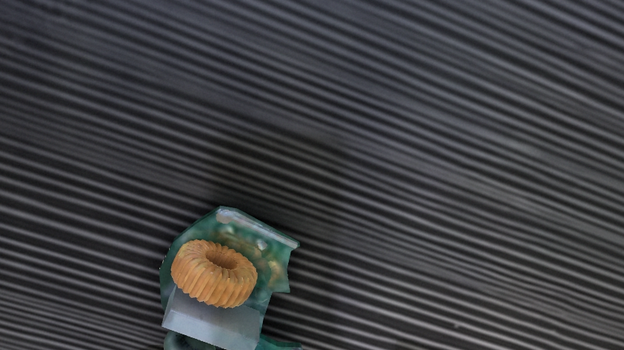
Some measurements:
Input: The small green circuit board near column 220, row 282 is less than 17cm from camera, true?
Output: Yes
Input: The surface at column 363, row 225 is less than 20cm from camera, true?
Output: Yes
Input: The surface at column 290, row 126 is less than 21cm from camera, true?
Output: Yes
